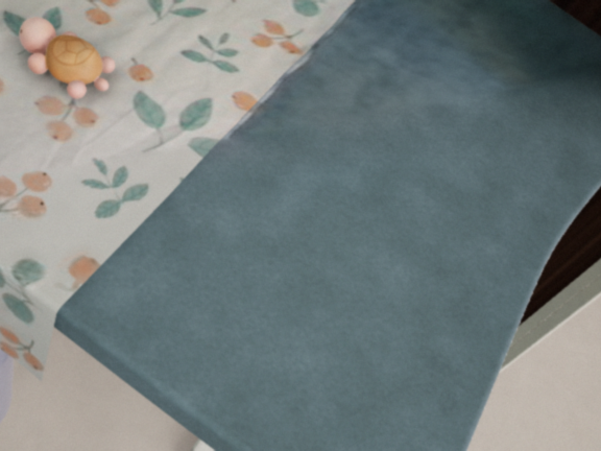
How far off is the point at (327, 351) from whoever took this picture? [meters] Roughly is fine. 0.63 m
What's the distance from my viewpoint to the point at (136, 251)? [meters] Roughly is fine. 0.62 m
What's the depth to the point at (182, 109)? [meters] Roughly is fine. 0.72 m
How far would I have to move to get from the point at (182, 109) to the point at (243, 258) in a straight line? [meters] Roughly is fine. 0.16 m
From the camera, how far is the point at (329, 228)? [meters] Roughly is fine. 0.69 m
